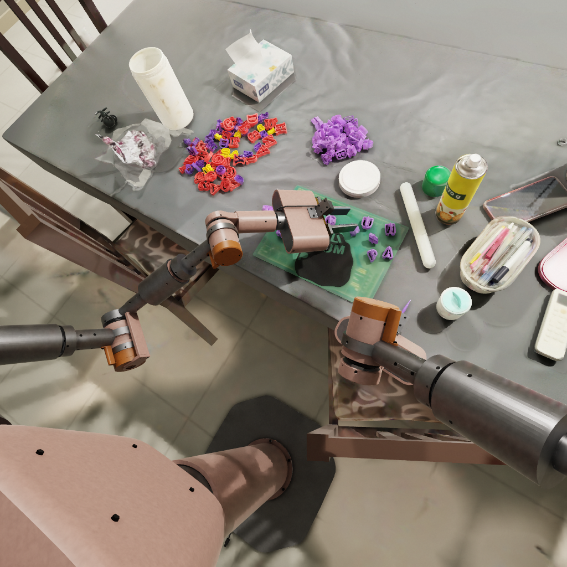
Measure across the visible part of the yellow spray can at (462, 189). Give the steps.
Real size ≈ 5.7 cm
Opposite edges: (447, 182), (473, 195)
Size in pixels = √((473 − 447)² + (195 − 182)²) = 29 px
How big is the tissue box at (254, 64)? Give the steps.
Real size ≈ 16.4 cm
Opposite edges: (232, 84), (275, 46)
Size in pixels = √((275 − 232)² + (84 − 46)²) = 57 px
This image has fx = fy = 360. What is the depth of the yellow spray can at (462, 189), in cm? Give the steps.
Depth = focal length × real size / size in pixels = 360 × 5.7 / 29 = 70.8 cm
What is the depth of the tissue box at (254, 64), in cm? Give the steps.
Depth = focal length × real size / size in pixels = 360 × 16.4 / 57 = 103.6 cm
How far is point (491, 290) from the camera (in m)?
0.70
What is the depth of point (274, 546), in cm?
128.3
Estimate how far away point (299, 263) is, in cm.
84.4
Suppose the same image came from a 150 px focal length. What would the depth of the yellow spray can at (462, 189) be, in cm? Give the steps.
Depth = focal length × real size / size in pixels = 150 × 5.7 / 29 = 29.5 cm
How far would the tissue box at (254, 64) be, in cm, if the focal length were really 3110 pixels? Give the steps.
Depth = focal length × real size / size in pixels = 3110 × 16.4 / 57 = 894.8 cm
